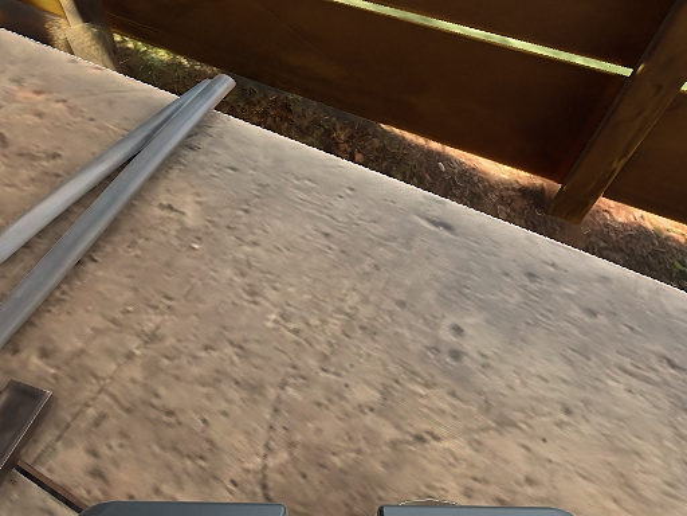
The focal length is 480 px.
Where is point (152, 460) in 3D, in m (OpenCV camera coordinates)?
(-0.109, 0.115, 0.274)

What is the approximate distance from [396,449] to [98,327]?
21.0cm

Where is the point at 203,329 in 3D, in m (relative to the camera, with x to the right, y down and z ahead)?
(-0.094, 0.048, 0.324)

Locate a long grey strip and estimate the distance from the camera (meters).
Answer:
(54,274), 0.332 meters

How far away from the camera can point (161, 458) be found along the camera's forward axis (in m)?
0.27

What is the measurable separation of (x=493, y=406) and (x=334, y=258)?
0.15 metres

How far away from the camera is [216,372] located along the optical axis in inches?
12.05

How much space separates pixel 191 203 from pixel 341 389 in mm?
198

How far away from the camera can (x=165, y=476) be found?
26.9 cm

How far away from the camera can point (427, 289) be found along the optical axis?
0.35 m

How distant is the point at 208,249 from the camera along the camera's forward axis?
0.36 m

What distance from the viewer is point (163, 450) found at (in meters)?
0.28

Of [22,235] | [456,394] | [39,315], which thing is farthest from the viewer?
[22,235]

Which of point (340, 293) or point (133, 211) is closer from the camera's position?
point (340, 293)

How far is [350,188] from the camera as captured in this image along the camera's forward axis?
1.343 feet

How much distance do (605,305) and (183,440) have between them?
0.986 feet

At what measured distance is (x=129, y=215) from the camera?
38.2 centimetres

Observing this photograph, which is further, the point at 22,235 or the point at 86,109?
the point at 86,109
